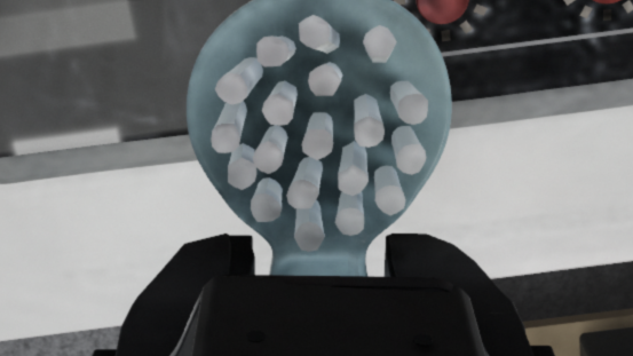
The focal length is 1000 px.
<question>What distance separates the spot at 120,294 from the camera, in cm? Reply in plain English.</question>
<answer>Somewhere near 26.0 cm.</answer>
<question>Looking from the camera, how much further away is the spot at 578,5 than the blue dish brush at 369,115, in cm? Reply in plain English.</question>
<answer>8.3 cm.</answer>
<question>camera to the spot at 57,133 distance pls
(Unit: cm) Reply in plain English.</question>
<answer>About 23.6 cm.</answer>
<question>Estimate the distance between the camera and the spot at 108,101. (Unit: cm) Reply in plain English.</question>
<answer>I'd say 23.2 cm.</answer>
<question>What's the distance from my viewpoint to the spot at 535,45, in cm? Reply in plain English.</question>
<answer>About 22.9 cm.</answer>
